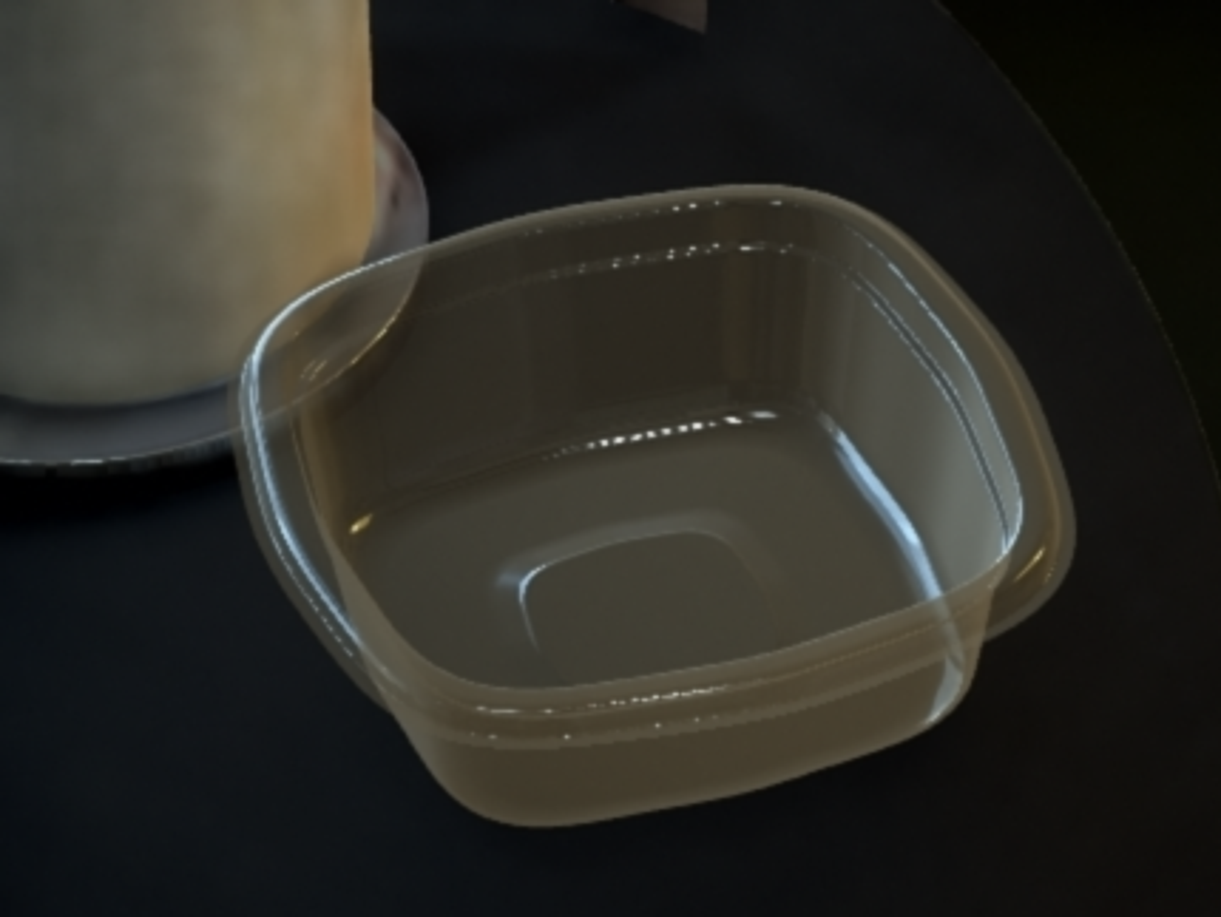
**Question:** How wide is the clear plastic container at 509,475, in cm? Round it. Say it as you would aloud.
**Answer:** eighteen centimetres

